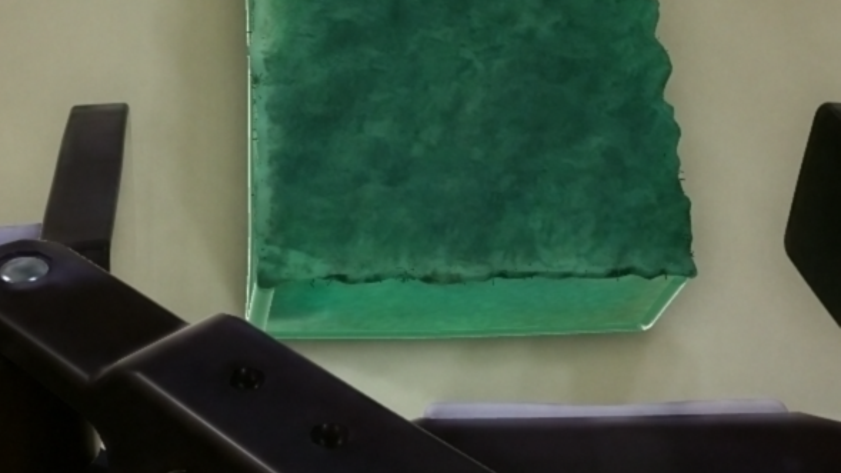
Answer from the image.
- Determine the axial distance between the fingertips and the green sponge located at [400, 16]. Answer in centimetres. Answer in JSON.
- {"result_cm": 2.2}
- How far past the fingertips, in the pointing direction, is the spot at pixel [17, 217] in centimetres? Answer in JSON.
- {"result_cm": 1.4}
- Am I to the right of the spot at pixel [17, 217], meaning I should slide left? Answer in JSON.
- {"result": true}
